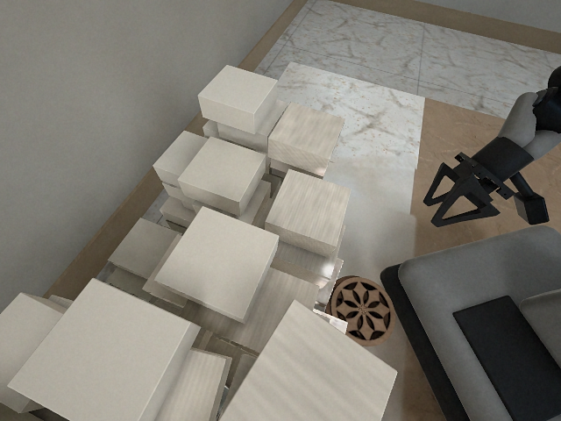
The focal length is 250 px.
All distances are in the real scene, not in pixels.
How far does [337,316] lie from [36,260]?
65.2cm

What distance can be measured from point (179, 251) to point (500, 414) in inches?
24.58

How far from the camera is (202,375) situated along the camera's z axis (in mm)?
224

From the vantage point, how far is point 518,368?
0.471 m

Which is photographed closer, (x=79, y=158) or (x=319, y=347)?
(x=319, y=347)

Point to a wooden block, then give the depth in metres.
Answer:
(217, 166), 0.378 metres

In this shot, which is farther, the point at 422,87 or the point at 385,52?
the point at 385,52

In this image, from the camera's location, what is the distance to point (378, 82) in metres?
1.285

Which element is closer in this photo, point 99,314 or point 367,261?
point 99,314

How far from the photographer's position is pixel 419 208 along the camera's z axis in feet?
2.930

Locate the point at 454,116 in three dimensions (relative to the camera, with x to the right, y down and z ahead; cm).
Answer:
(84.0, -45.5, 118.5)

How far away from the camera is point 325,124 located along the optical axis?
0.405m

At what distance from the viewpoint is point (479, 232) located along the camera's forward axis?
2.813ft

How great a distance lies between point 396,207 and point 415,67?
1007mm

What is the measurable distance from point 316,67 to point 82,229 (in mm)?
1276

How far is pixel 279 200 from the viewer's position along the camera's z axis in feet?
1.142

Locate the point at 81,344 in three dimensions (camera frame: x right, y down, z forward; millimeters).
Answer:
(-157, 105, 193)

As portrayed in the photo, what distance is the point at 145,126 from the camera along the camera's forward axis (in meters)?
0.697
